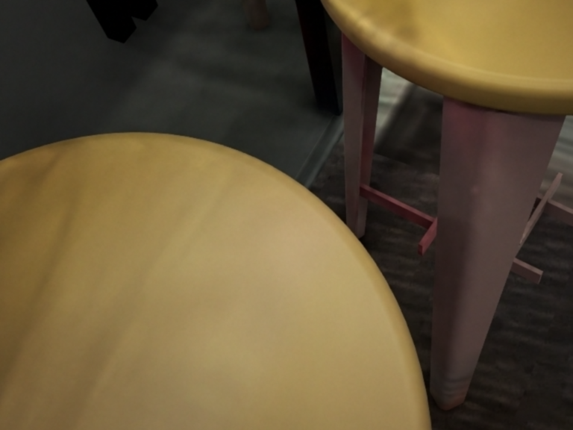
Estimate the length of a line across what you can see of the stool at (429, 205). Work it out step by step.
Real span ~ 27.2 cm
Edge pixels: (346, 205), (563, 205)
Span in pixels = 563 - 346 = 217 px
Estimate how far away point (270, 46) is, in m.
1.279
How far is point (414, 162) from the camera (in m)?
1.085
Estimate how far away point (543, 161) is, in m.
0.453
